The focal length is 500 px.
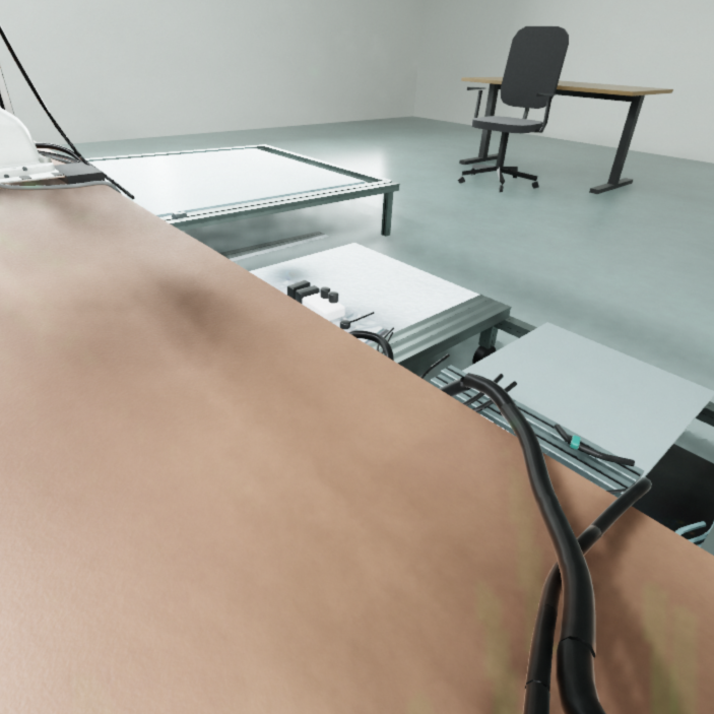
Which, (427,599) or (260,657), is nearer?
(260,657)

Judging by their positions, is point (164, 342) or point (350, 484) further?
point (164, 342)

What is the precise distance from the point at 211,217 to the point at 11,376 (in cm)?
190.1

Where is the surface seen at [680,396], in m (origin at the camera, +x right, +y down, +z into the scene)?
(0.769, 0.093, 1.186)

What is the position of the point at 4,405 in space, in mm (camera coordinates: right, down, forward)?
(-205, 28, 287)

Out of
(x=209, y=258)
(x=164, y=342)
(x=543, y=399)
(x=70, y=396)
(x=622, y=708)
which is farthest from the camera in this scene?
(x=543, y=399)

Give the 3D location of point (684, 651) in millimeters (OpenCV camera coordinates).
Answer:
(120, 108, 186)

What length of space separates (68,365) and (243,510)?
0.178m

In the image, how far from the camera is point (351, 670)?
17.5 cm

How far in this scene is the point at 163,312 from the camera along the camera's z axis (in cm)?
39.1

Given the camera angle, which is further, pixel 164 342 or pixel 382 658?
pixel 164 342

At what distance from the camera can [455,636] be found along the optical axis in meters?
0.187

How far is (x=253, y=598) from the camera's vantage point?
196 millimetres

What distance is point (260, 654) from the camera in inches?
7.03

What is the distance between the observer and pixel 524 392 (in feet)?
3.857

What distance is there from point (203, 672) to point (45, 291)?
35.9cm

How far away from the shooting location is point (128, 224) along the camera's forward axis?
566 mm

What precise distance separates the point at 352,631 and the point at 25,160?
787mm

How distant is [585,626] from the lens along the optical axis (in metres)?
0.147

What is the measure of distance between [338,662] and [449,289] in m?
1.547

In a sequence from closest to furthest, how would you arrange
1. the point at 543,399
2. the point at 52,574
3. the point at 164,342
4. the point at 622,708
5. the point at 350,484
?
1. the point at 622,708
2. the point at 52,574
3. the point at 350,484
4. the point at 164,342
5. the point at 543,399

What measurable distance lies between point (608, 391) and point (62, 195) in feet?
3.845

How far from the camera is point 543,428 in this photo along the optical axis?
1020mm
